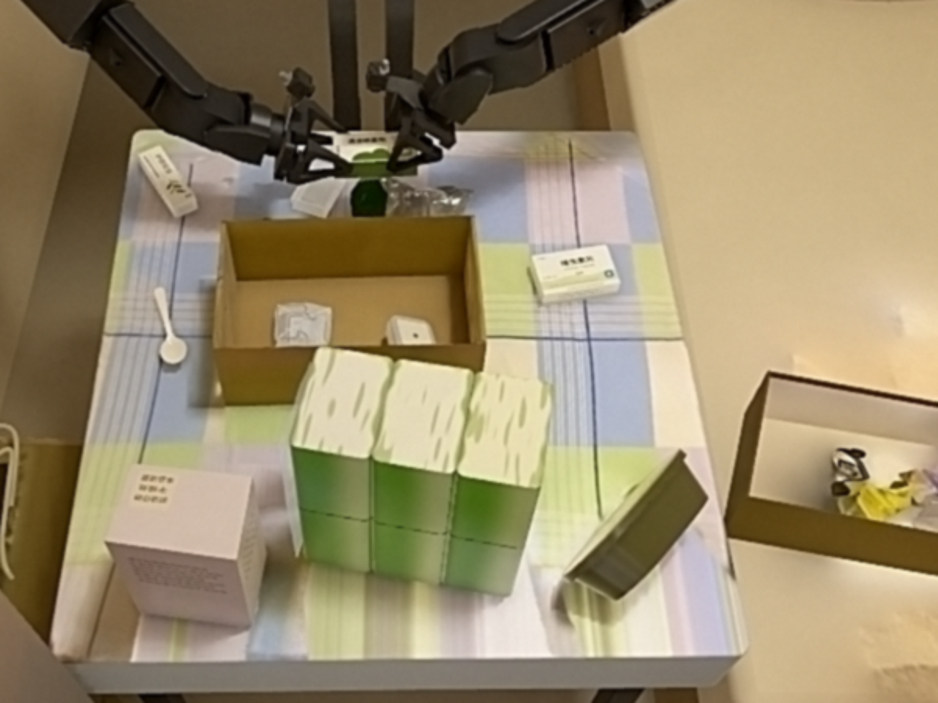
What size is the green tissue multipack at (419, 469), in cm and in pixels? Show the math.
True span ≈ 27.1 cm
Edge pixels: (278, 443), (539, 492)
Apparent span = √((539 - 278)² + (492 - 443)²) = 266 px
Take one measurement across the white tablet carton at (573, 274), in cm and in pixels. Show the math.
True span ≈ 11.4 cm
Edge pixels: (534, 281), (615, 268)
Apparent span = √((615 - 534)² + (281 - 268)²) = 82 px
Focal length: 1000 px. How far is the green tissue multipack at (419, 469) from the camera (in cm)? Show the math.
Depth = focal length × true span / apparent span = 1000 × 27.1 / 266 = 101.9 cm
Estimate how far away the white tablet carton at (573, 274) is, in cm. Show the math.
Depth = focal length × true span / apparent span = 1000 × 11.4 / 82 = 139.0 cm
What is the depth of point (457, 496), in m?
1.007
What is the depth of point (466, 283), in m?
1.393
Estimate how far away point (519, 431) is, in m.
0.993
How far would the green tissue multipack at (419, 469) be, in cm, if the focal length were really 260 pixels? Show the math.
Depth = focal length × true span / apparent span = 260 × 27.1 / 266 = 26.5 cm
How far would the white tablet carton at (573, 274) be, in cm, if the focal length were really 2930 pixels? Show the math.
Depth = focal length × true span / apparent span = 2930 × 11.4 / 82 = 407.3 cm
